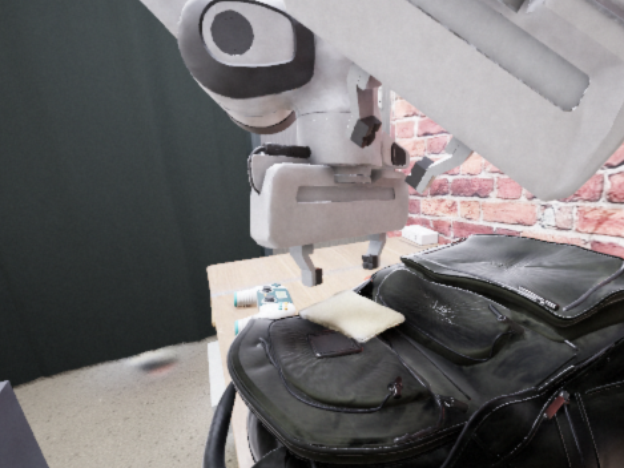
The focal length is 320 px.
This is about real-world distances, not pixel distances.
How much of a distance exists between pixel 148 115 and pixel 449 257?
184.8 cm

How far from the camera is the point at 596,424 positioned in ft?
0.63

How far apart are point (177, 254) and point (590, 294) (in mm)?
2070

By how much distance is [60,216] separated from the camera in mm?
1924

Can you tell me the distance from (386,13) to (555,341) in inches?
11.58

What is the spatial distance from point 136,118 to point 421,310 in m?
1.93

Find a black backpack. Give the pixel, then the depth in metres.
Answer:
(358, 463), 0.193 metres

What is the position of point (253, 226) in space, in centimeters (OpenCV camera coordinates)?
(-4.3, -0.4, 30.6)

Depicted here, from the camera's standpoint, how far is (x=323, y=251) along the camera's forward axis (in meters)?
1.06

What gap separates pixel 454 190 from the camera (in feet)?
3.25

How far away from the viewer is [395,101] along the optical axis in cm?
118.9

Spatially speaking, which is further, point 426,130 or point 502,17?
point 426,130

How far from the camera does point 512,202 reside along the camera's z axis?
76.7 centimetres

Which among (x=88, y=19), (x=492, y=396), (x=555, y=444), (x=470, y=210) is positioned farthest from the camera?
(x=88, y=19)

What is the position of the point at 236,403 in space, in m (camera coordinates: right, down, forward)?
(-0.088, 0.227, 0.441)

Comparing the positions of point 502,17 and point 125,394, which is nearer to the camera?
point 502,17

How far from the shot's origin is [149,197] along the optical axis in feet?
6.56

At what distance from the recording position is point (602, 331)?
23.6 cm
